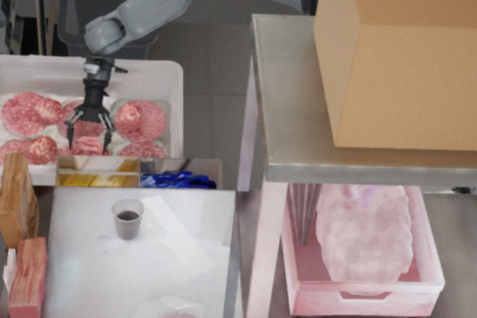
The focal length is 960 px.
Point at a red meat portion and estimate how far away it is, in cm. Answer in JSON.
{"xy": [49, 115], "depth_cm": 257.4}
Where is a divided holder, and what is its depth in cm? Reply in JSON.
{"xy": [121, 163], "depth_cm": 241.5}
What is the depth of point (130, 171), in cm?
243.5
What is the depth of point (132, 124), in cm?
259.4
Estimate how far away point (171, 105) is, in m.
2.685
